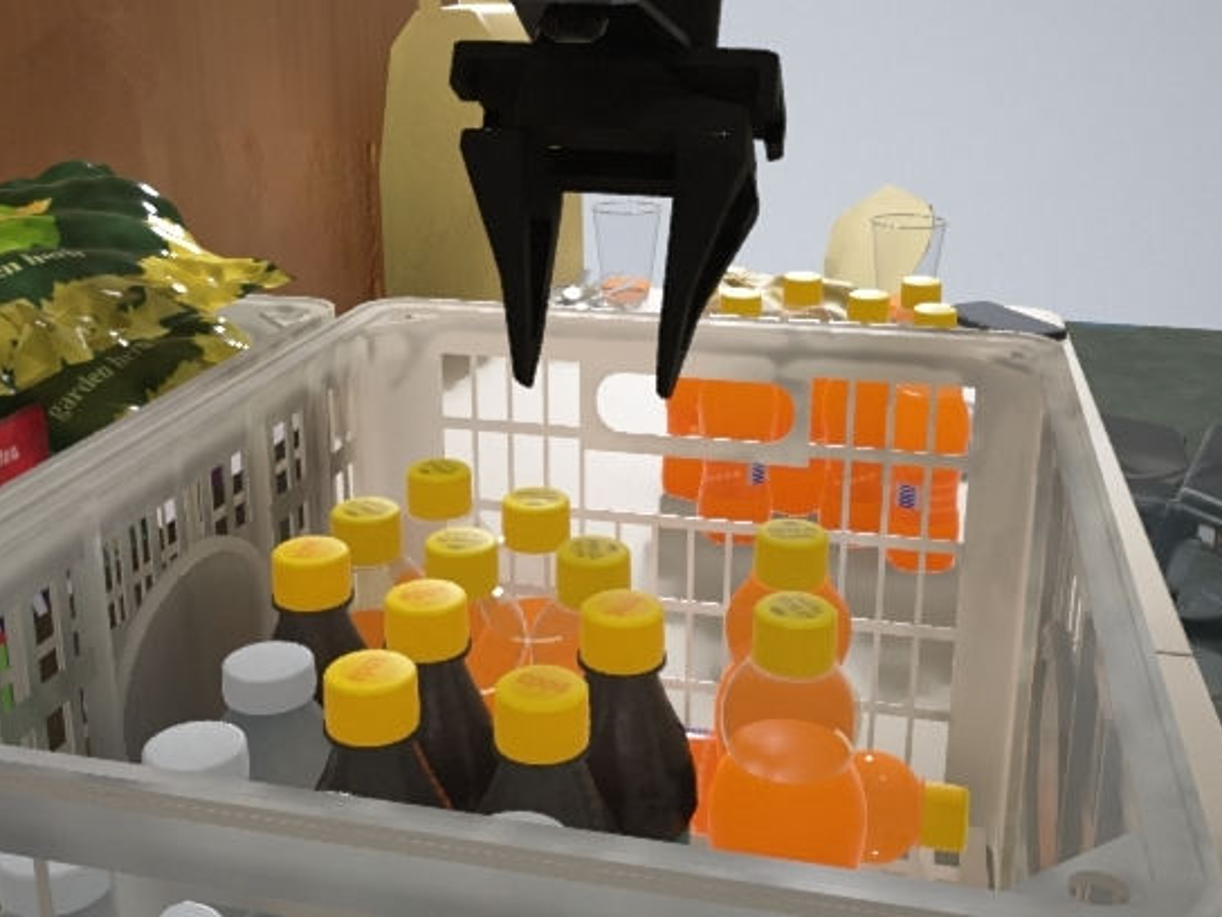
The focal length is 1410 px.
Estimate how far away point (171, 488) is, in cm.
48.1
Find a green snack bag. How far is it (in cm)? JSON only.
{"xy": [102, 266], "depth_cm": 57.2}
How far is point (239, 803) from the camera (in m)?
0.264
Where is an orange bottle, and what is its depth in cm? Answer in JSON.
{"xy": [767, 781], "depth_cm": 47.2}
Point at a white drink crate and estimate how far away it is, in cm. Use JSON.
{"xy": [1095, 785], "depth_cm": 35.6}
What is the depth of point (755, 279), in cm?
171.6
